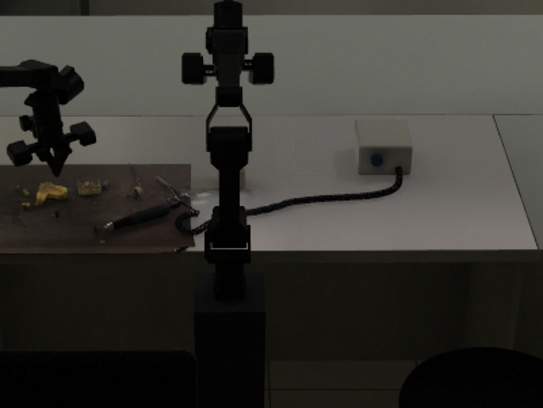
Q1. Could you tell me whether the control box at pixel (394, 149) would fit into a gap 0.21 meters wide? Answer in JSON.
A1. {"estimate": true}

